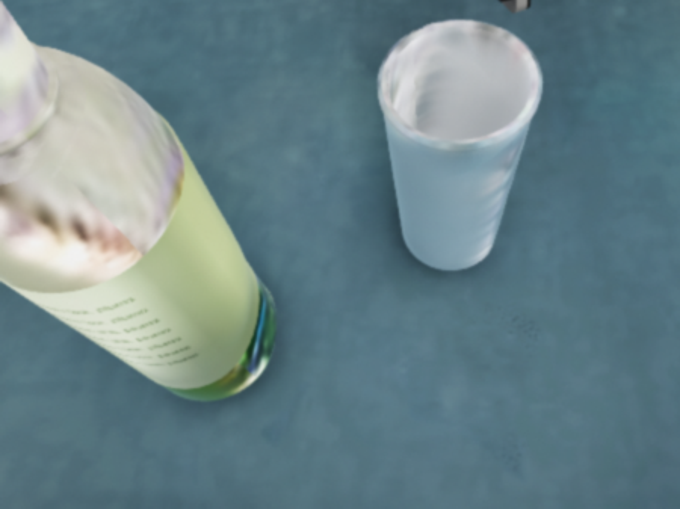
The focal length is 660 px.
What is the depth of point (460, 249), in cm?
29.3
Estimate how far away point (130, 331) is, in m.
0.20
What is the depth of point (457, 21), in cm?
23.6
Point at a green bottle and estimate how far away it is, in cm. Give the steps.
Position in the image: (157, 287)
Endpoints: (68, 324), (184, 148)
Span in pixels = √((184 - 68)² + (324 - 148)²) = 211 px
Real span ≈ 5.9 cm
Depth = focal length × real span / span in pixels = 660 × 5.9 / 211 = 18.5 cm
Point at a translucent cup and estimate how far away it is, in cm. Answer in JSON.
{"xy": [446, 203], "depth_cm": 25.1}
